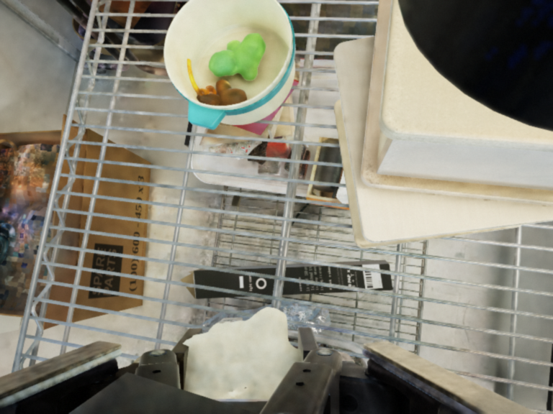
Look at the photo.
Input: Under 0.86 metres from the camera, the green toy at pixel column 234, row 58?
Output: yes
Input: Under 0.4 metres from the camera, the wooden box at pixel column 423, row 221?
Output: yes
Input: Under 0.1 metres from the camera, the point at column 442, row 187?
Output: no
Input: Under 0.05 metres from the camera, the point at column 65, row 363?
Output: no
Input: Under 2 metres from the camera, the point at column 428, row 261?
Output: yes
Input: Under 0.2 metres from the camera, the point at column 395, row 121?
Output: yes
